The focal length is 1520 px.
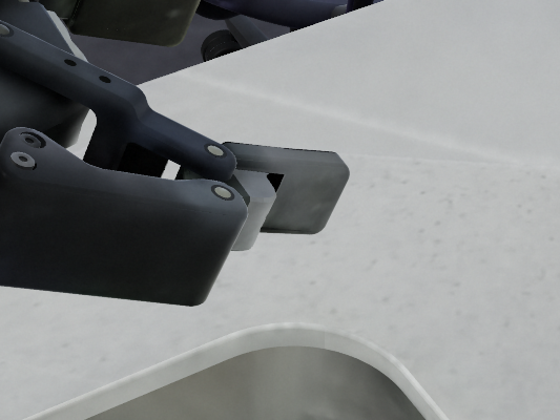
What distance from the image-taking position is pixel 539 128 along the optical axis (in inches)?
24.11

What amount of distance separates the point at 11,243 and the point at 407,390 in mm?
232

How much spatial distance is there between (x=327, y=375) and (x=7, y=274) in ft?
0.838

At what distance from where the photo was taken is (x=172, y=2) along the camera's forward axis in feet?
1.454

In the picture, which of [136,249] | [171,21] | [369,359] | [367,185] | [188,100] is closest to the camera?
[136,249]

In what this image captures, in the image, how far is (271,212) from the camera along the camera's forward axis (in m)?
0.379

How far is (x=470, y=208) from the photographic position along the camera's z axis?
1.896 feet

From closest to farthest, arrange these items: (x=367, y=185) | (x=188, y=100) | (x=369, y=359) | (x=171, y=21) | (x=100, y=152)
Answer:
(x=100, y=152) < (x=171, y=21) < (x=369, y=359) < (x=367, y=185) < (x=188, y=100)

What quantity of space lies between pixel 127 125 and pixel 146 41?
3.94 inches

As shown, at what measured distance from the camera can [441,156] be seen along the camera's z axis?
23.67 inches

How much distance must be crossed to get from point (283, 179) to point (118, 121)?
4.5 cm

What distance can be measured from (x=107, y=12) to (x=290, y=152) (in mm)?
89

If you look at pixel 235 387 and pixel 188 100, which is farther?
pixel 188 100

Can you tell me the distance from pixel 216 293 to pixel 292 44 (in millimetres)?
155

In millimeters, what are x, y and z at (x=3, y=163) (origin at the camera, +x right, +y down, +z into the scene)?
(-57, -10, 314)

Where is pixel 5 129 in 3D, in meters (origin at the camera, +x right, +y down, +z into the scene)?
(-0.060, -0.018, 0.336)

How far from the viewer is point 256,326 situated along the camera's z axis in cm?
53.5

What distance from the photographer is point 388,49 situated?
25.85 inches

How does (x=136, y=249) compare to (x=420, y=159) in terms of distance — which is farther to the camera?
(x=420, y=159)

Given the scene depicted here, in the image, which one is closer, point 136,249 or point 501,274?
point 136,249

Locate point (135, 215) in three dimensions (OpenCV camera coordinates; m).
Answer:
(-0.031, 0.001, 0.325)

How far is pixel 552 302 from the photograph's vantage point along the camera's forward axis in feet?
1.767

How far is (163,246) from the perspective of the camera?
1.091 feet
